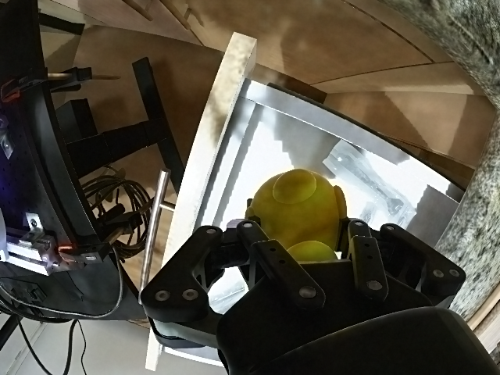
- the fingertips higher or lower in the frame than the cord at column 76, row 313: higher
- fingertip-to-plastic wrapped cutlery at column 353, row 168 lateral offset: 9.2 cm to the right
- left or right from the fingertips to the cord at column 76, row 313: left
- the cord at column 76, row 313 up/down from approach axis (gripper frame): 23.5 cm down
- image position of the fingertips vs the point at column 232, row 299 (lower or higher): higher
